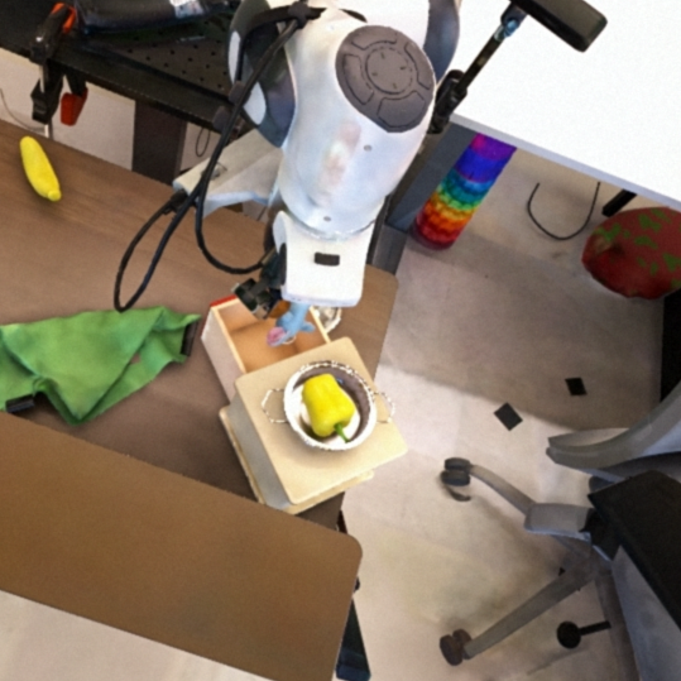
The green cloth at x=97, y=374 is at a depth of 796 mm.
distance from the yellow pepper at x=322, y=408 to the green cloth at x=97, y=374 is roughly 278 mm
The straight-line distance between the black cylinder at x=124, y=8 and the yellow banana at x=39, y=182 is 253 mm.
